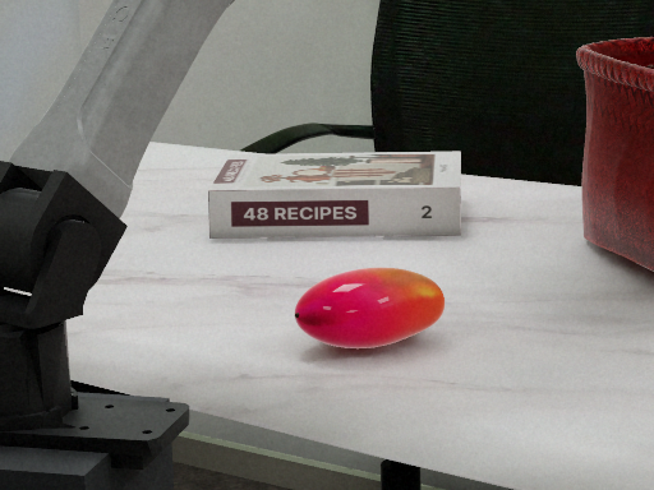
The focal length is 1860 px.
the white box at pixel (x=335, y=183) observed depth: 1.60 metres
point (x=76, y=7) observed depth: 3.06 metres
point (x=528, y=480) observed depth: 1.08 metres
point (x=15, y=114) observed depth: 2.98 metres
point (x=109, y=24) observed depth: 1.16 metres
